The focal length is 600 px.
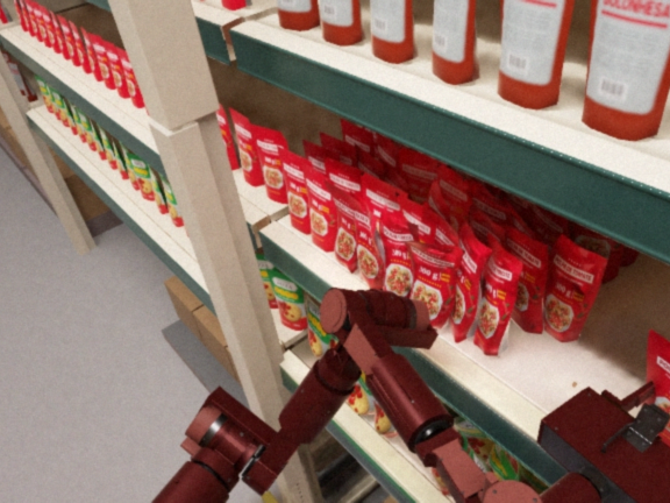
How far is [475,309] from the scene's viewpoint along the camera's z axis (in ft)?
3.05

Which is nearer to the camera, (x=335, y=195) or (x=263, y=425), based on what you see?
(x=263, y=425)

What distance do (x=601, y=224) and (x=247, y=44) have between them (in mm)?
686

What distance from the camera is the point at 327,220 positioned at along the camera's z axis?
1161 millimetres

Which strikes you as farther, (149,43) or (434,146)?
(149,43)

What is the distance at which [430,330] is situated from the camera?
87.1 cm

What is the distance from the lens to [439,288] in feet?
3.16

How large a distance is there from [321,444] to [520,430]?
1301 millimetres

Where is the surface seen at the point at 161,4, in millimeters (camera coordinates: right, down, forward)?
(-271, -386, 947)

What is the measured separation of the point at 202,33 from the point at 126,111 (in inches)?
33.47

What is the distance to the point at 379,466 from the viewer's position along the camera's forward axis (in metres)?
1.26

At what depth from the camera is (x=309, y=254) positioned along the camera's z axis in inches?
47.75

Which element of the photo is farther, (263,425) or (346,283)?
(346,283)

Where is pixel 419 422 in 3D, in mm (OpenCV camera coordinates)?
(91, 183, 643)

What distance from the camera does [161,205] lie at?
2.10 m

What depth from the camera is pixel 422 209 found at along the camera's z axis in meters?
1.00

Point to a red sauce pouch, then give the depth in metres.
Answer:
(498,267), 0.903 metres

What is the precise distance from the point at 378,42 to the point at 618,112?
371mm
